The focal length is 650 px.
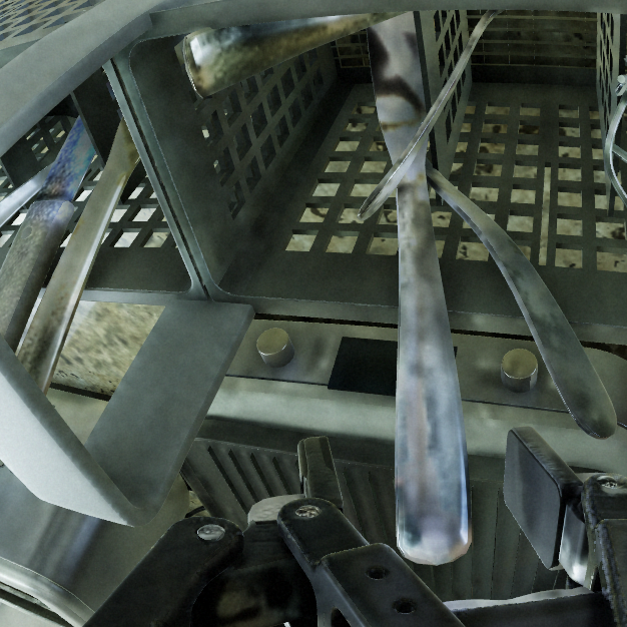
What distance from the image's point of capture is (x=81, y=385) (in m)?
0.588

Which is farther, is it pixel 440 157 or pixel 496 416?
pixel 496 416

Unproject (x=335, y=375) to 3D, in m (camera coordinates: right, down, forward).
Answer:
(0.012, 0.033, 0.348)

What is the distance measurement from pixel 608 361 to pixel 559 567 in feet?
0.698

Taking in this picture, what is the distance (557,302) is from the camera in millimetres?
170

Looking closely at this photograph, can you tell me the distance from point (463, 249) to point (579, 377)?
19.9 cm

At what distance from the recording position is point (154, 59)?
158 mm

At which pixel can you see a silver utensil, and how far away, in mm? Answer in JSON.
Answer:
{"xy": [449, 534], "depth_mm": 152}

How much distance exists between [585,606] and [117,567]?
0.513 metres

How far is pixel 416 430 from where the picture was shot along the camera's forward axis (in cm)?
16.0

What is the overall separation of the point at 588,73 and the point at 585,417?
0.560 feet

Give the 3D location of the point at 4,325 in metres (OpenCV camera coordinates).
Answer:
(-0.107, 0.003, 0.208)

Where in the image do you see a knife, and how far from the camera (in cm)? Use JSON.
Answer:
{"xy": [12, 300], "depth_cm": 21.1}

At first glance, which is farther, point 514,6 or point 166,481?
point 166,481

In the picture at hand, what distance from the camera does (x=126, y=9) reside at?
14.0 centimetres

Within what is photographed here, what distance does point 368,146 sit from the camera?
9.62 inches

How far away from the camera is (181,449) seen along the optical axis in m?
0.163

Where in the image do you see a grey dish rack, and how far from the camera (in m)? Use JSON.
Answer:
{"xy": [244, 196], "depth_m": 0.213}

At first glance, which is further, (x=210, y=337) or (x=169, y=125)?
(x=210, y=337)

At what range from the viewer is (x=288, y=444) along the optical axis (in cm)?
36.0
